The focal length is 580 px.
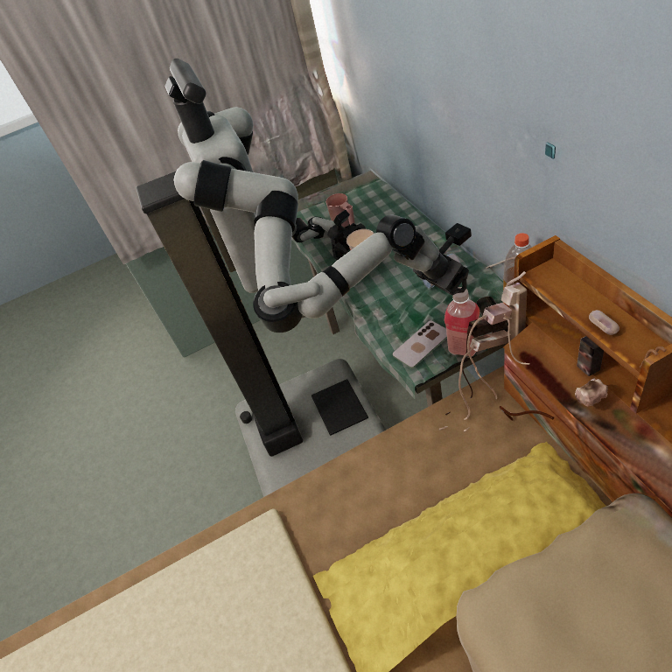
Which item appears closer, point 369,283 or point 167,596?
point 167,596

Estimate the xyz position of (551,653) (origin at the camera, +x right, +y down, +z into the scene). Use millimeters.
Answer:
(361, 531, 973)

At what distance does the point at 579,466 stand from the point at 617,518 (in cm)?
26.5

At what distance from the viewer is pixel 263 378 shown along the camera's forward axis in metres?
1.79

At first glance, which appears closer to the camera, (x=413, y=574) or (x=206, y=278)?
(x=413, y=574)

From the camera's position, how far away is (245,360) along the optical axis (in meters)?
1.72

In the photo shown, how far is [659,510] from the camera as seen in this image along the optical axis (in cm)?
111.0

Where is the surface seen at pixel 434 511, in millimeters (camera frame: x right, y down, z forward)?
(225, 402, 1331)

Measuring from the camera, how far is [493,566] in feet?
3.74

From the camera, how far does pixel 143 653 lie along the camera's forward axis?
1.26 m

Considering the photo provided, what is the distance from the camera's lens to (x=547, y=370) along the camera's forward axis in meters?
1.35

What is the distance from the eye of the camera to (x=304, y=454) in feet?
6.55

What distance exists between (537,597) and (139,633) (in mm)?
857

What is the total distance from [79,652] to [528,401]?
119.5cm

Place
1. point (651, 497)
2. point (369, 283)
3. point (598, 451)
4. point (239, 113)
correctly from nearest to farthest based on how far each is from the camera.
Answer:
point (651, 497)
point (598, 451)
point (239, 113)
point (369, 283)

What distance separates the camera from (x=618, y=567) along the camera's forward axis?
3.436 feet

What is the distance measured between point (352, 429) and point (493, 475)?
72.6 cm

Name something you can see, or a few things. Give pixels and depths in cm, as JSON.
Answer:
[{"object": "pink drink bottle", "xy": [453, 313], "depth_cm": 144.6}, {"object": "white rectangular slab", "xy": [432, 334], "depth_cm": 161.3}, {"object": "dark box", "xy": [586, 358], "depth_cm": 126.1}]
